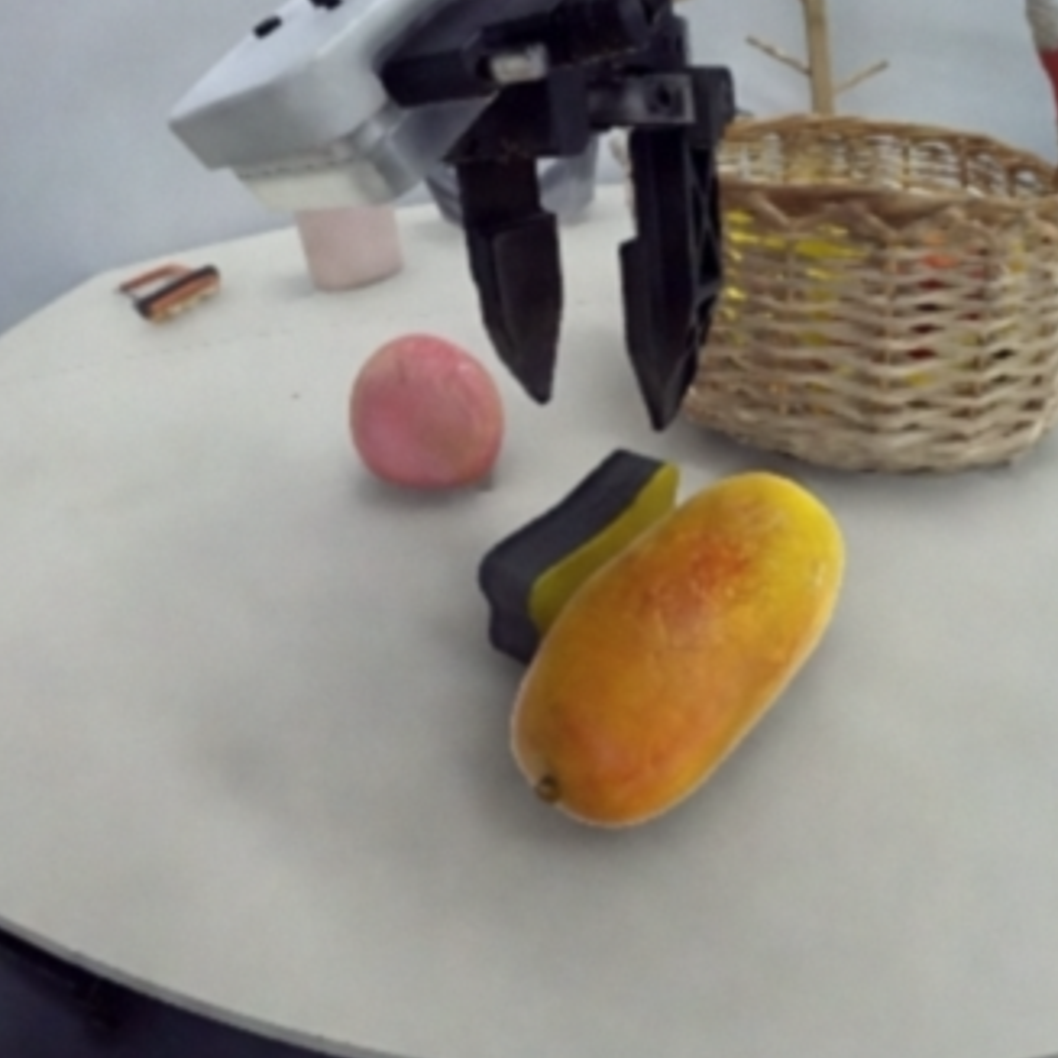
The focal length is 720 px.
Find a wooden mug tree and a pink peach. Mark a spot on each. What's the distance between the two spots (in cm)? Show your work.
Wooden mug tree: pixel (823, 59), depth ≈ 51.3 cm
Pink peach: pixel (412, 393), depth ≈ 24.8 cm
Offset across the image ≈ 51.3 cm
Depth offset = 51.3 - 24.8 = 26.5 cm
Distance = √(offset across the image² + depth offset²) = √(51.3² + 26.5²) = 57.7 cm
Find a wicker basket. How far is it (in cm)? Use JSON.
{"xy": [1007, 431], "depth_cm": 21.4}
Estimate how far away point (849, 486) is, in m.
0.24
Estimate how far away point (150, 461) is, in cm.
35.0
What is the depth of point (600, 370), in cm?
34.1
